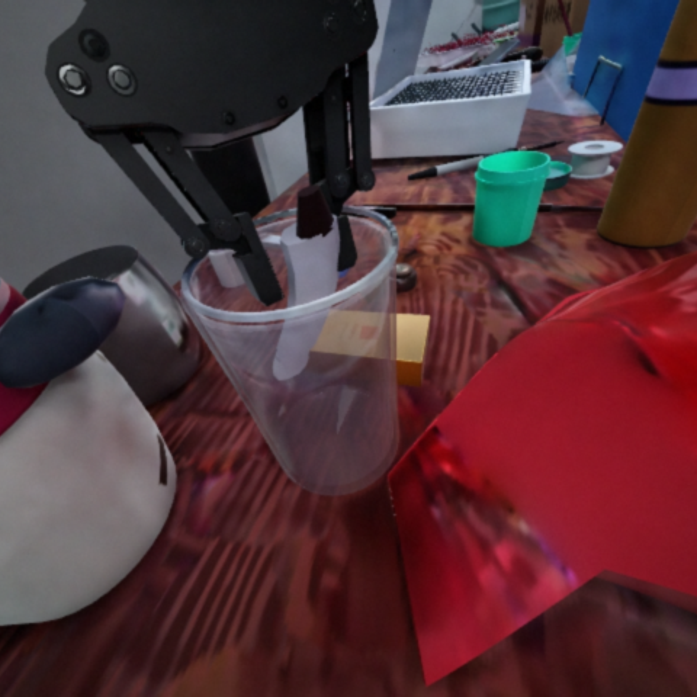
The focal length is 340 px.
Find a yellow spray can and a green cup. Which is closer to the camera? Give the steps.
Yellow spray can: pixel (681, 153), depth ≈ 25.1 cm
Green cup: pixel (503, 183), depth ≈ 30.5 cm
Compare the depths: 25.1 < 30.5
Closer to the camera: yellow spray can
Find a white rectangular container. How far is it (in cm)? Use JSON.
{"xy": [481, 115], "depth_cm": 50.3}
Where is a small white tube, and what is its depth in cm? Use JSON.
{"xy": [305, 263], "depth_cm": 11.3}
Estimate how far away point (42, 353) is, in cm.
11.8
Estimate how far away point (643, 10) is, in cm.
46.9
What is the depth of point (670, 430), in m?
0.141
